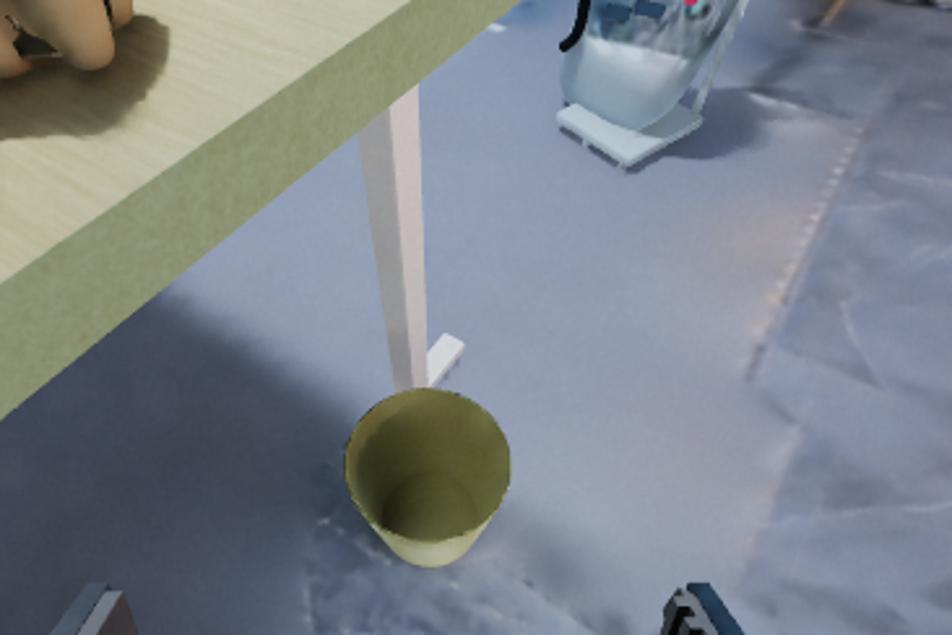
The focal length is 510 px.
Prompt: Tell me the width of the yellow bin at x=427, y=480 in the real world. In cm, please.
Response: 21.9

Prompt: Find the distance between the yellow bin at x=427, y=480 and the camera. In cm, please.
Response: 91.5

